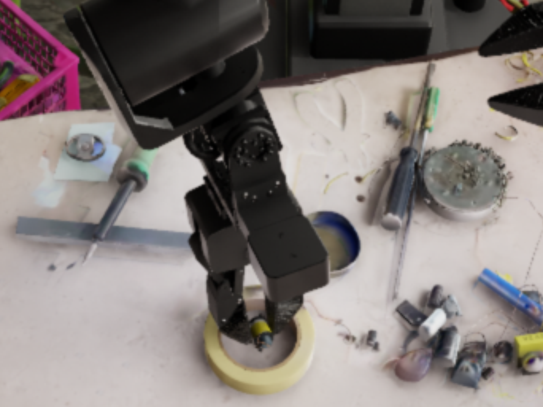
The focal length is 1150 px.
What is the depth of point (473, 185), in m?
1.083
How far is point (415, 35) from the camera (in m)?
1.726
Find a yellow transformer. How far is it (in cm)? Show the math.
Pixel: (542, 348)
Edge pixels: (531, 374), (536, 333)
Apparent span = sqrt((536 - 531)**2 + (374 - 333)**2) = 41 px
Actual span ~ 3.5 cm
Distance = focal length * actual span / apparent span = 1150 * 3.5 / 41 = 98.2 cm
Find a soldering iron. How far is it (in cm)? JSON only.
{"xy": [130, 178], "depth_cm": 110.5}
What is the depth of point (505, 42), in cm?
94.1
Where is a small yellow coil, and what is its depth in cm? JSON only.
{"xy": [261, 334], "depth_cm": 99.5}
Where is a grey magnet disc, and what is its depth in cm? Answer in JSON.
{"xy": [459, 174], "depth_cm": 109.0}
